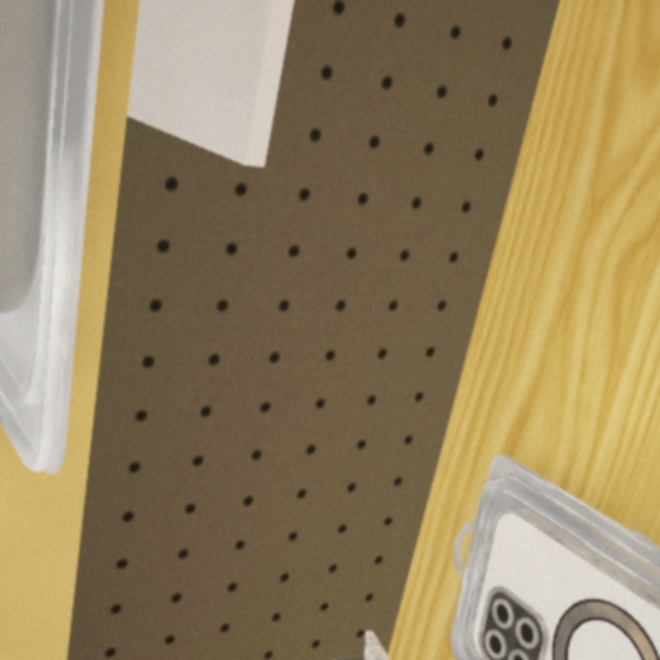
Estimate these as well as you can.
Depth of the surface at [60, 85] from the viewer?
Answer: 9.8 cm.
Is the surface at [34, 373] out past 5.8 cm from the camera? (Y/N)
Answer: Y.
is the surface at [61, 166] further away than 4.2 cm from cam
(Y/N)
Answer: Y.
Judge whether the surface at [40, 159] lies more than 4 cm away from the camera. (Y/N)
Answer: Y.
